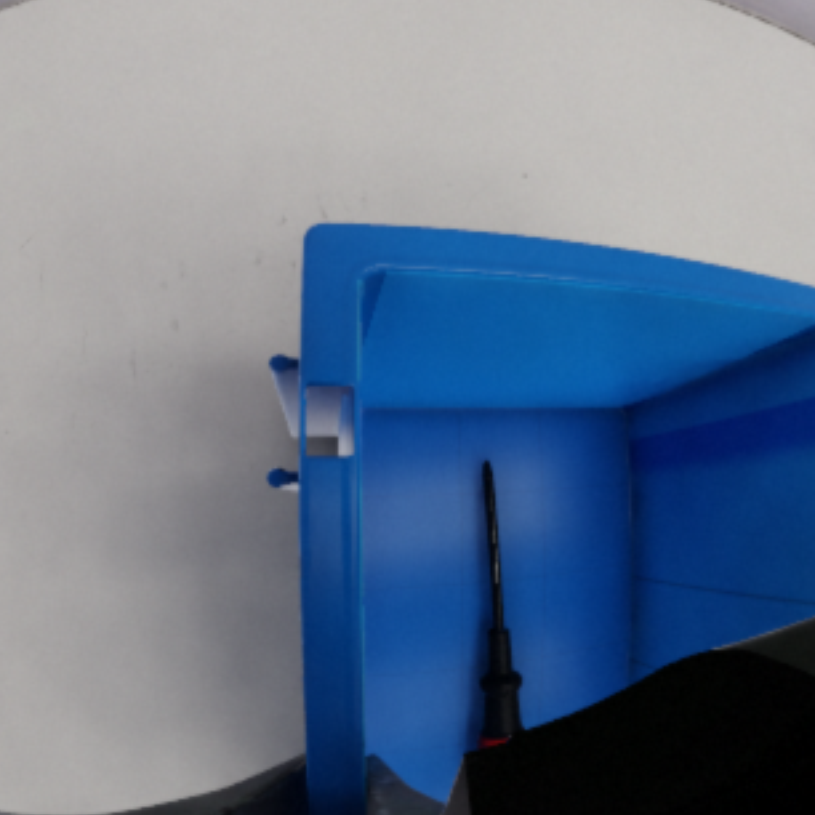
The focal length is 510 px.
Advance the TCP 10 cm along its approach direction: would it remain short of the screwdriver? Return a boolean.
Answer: False
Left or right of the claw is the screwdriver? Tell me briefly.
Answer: Horizontally, the screwdriver is offset from the gripper to the right.
